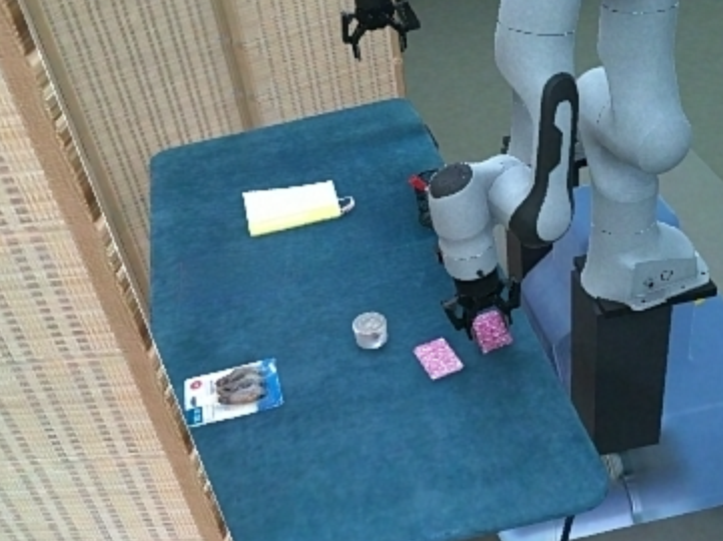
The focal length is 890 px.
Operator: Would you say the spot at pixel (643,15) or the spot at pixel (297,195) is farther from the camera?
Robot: The spot at pixel (297,195).
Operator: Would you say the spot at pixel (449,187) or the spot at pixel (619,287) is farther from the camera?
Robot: The spot at pixel (619,287).
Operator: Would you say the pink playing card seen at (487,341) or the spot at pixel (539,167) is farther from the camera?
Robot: The pink playing card seen at (487,341).
